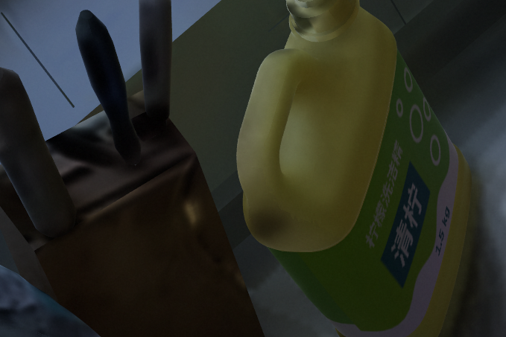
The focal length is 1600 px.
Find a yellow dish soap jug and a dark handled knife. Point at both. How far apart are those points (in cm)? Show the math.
Yellow dish soap jug: pixel (378, 223), depth ≈ 89.6 cm
Dark handled knife: pixel (108, 84), depth ≈ 83.2 cm
Offset in the image plane ≈ 16.3 cm
Depth offset = 89.6 - 83.2 = 6.4 cm
Distance = √(offset in the image plane² + depth offset²) = √(16.3² + 6.4²) = 17.5 cm
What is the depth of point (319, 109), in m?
0.869
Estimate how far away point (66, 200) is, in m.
0.855
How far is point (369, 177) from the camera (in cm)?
87.9
